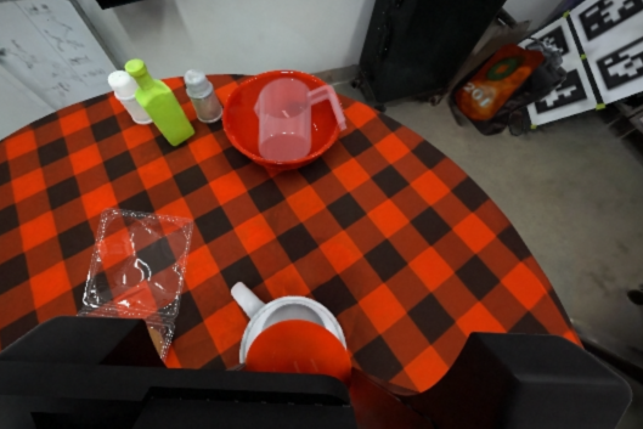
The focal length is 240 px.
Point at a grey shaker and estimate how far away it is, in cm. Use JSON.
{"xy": [210, 109], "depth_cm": 37.5}
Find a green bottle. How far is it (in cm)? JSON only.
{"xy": [164, 99], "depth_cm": 31.2}
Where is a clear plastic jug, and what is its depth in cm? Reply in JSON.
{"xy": [283, 109], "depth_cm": 30.7}
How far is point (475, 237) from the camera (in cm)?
32.3
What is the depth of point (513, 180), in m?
1.196
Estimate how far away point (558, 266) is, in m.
1.037
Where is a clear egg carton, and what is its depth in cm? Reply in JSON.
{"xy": [154, 247], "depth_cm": 30.1}
